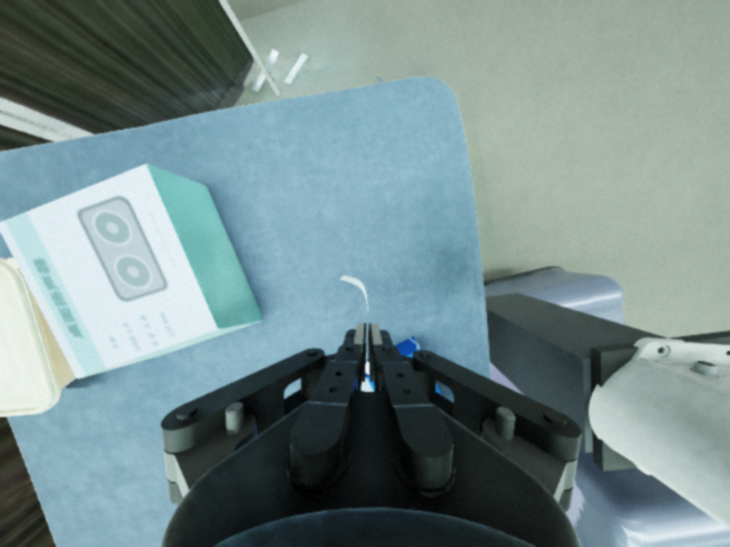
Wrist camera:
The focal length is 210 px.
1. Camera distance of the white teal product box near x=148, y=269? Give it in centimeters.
Approx. 20.5 centimeters.
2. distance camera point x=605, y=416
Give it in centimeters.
Approx. 26.4 centimeters.
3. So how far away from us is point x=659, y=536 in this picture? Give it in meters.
Approx. 0.277 meters.
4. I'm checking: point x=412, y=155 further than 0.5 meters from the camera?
No.
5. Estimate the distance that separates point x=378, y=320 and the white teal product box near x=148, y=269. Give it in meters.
Approx. 0.248 meters.
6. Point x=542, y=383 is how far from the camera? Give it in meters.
Approx. 0.360 meters.
